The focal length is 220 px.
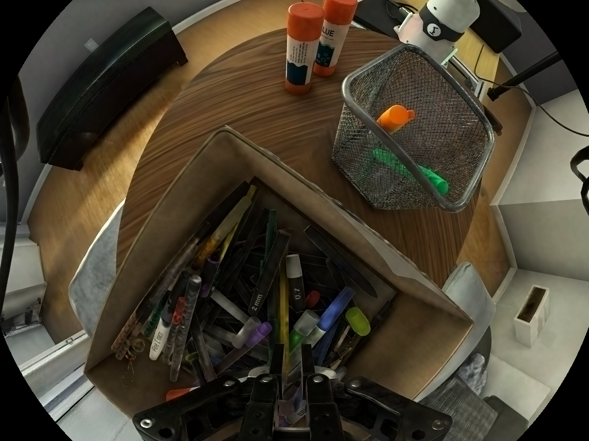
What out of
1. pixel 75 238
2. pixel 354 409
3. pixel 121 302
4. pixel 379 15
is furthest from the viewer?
pixel 75 238

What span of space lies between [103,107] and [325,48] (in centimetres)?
155.7

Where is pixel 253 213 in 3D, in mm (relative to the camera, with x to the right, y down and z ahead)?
(-37, -6, 194)

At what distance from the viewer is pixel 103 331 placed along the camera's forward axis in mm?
97

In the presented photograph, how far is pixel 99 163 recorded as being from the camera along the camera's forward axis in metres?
1.078

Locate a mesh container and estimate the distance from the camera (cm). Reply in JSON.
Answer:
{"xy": [358, 149], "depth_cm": 20.6}

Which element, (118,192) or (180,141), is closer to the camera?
(180,141)

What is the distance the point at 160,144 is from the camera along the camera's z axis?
0.197 meters

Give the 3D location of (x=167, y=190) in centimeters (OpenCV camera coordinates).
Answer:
(-6.1, -1.5, 9.1)

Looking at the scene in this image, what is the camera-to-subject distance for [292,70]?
16.9 centimetres

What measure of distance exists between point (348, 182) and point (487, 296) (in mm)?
668

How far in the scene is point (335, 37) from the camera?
0.146m

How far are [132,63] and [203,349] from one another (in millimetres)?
1528

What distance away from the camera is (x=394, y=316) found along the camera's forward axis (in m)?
0.184

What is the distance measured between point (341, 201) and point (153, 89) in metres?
1.656

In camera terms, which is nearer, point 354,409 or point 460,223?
point 354,409

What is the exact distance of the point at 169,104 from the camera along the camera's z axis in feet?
3.669

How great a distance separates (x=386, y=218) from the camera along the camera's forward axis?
8.20 inches

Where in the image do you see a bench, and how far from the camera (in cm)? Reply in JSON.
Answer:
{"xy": [67, 139], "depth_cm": 77.0}
